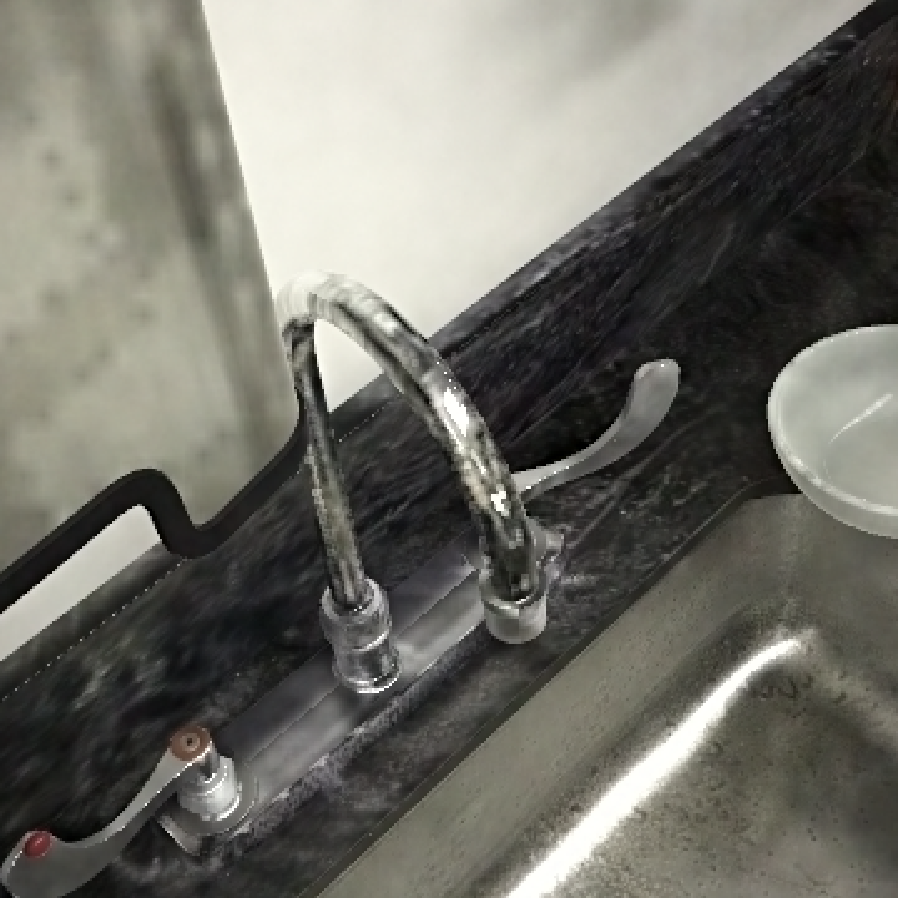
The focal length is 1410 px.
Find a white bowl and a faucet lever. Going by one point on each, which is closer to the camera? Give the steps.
White bowl: pixel (876, 412), depth ≈ 77.7 cm
Faucet lever: pixel (180, 759), depth ≈ 62.7 cm
Comparison: 62.7 < 77.7
Answer: faucet lever
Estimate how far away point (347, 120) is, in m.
0.626
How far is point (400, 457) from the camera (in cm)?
74.5
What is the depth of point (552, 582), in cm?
73.9
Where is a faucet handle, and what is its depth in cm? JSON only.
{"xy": [632, 427], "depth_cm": 71.2}
